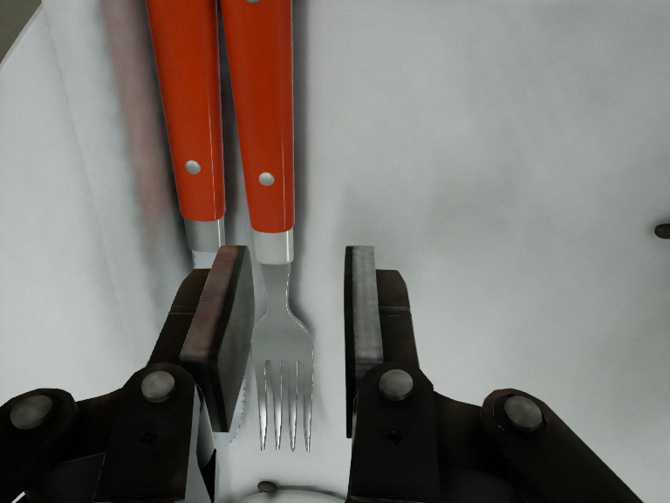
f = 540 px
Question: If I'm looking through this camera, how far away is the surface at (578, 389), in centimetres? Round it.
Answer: 22 cm.

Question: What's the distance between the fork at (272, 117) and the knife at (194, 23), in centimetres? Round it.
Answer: 3 cm.

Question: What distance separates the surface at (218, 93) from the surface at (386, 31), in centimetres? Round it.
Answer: 5 cm.

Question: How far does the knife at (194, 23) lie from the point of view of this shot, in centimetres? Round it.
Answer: 14 cm.

